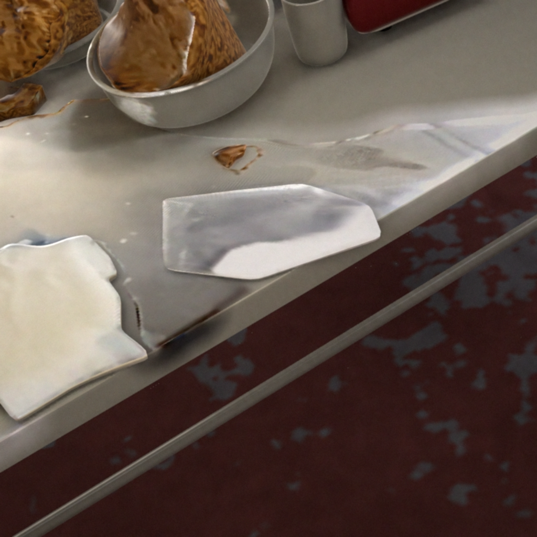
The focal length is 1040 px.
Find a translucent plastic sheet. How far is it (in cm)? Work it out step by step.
Location: (255, 234)
Edge pixels: (162, 244), (376, 220)
Size in the image = √((376 - 162)² + (244 - 220)²) = 215 px
Actual size ≈ 24.0 cm
Depth = focal length × actual size / size in the image = 1040 × 24.0 / 215 = 116.1 cm
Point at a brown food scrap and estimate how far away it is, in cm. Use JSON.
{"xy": [10, 106], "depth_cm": 140.9}
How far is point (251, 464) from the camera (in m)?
1.957
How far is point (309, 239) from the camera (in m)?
1.122
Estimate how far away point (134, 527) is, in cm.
191.8
